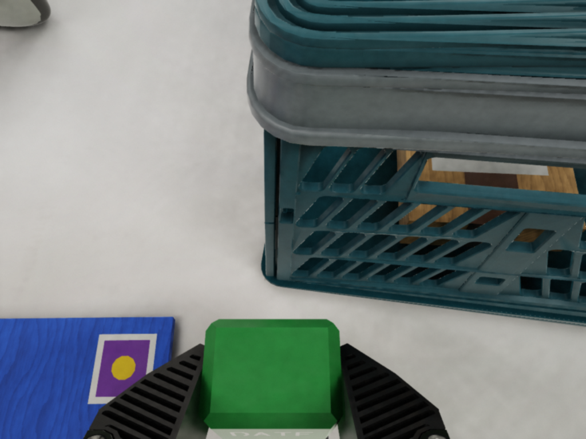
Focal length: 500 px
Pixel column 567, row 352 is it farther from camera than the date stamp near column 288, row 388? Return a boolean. true
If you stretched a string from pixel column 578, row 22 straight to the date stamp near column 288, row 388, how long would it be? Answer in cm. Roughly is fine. 12 centimetres
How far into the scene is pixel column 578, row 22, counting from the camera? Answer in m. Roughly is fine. 0.11 metres
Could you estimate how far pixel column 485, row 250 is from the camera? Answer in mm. 203 millimetres
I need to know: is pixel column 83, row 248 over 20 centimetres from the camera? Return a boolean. true
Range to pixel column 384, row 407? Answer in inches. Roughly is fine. 6 inches
